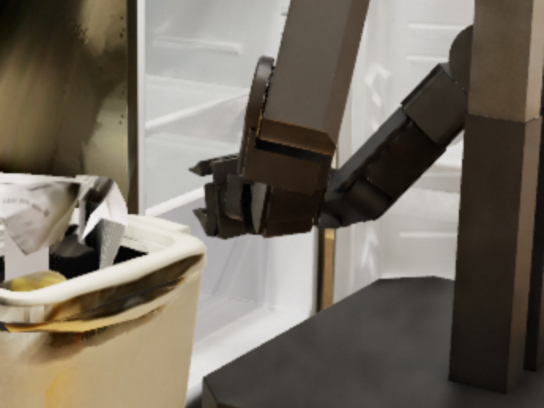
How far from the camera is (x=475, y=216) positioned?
7.286ft

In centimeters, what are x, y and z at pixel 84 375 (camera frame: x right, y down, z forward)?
(-21.5, 19.7, 206.3)

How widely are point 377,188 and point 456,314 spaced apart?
266 millimetres

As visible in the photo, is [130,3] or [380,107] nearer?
[130,3]

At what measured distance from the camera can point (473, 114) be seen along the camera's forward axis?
2.193 metres

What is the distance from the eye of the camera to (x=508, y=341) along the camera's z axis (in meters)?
2.236

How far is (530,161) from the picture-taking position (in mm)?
2192

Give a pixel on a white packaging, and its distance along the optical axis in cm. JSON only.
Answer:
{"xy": [27, 208], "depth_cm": 216.0}

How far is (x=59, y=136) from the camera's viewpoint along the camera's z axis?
7.857 ft

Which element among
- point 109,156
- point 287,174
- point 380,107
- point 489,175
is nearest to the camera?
point 287,174

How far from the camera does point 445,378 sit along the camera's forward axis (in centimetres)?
230.1

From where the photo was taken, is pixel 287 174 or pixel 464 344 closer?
pixel 287 174

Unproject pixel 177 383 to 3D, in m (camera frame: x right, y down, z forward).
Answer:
(-0.116, 0.220, 2.201)

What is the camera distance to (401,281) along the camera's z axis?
267.0cm

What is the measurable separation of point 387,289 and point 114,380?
0.638 metres

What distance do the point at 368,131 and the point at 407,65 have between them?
11.7 centimetres

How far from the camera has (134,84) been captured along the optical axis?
2334 millimetres

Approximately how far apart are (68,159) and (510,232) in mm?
602
